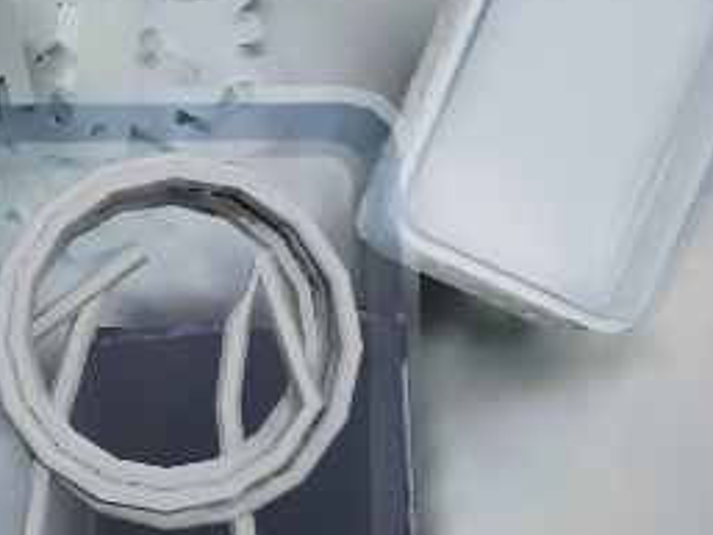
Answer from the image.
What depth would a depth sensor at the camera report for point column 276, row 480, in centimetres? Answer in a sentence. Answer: It's about 11.8 centimeters away.
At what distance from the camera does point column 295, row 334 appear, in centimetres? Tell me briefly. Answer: Looks like 12.0 centimeters.
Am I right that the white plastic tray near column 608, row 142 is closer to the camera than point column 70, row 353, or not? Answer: No
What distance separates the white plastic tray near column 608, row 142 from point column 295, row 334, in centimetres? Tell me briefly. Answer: Straight line: 12.2 centimeters.
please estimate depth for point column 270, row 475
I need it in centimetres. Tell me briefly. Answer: Around 11.9 centimeters.
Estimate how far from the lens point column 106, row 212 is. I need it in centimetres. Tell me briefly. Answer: Estimated at 12.0 centimeters.
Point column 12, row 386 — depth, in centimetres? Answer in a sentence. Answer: I'd say 11.1 centimeters.
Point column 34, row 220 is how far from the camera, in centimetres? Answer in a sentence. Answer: I'd estimate 11.4 centimeters.
